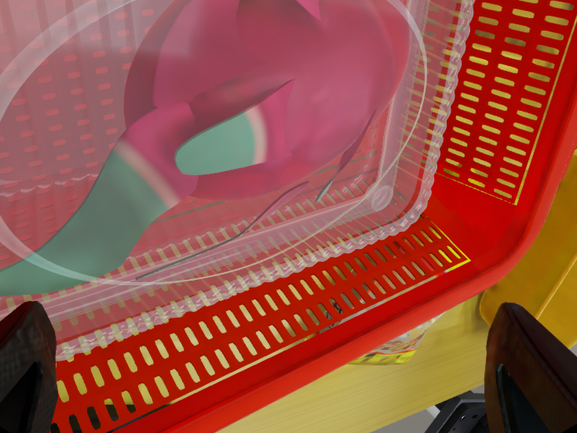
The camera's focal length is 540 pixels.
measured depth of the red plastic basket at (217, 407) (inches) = 8.8
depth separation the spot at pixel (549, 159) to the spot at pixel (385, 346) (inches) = 5.1
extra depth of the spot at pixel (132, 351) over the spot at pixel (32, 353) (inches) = 4.9
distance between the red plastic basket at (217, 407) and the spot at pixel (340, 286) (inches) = 3.5
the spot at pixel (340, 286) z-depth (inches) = 10.9
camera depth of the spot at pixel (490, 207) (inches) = 12.4
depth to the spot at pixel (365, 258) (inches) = 11.5
